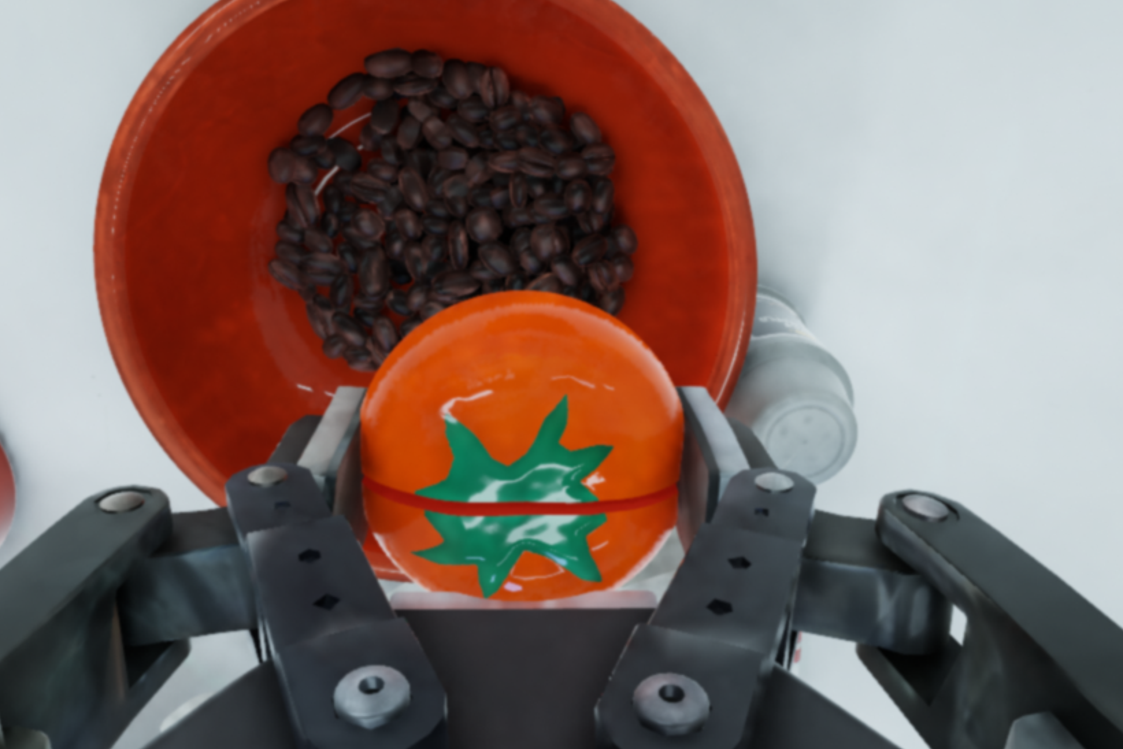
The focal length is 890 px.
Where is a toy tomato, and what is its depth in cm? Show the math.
Pixel: (532, 475)
Edges: (360, 445), (683, 445)
Size in pixels = 683 - 360 = 323 px
True size: about 5.3 cm
Depth = focal length * true size / size in pixels = 890 * 5.3 / 323 = 14.6 cm
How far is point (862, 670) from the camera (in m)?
0.33
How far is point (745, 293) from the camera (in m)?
0.22
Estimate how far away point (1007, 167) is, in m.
0.27
